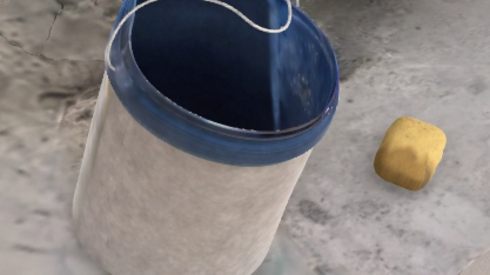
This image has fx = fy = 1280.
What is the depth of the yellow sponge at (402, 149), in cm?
130.1
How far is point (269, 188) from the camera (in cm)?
110.8
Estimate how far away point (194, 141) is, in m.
1.058
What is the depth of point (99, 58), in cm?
147.9
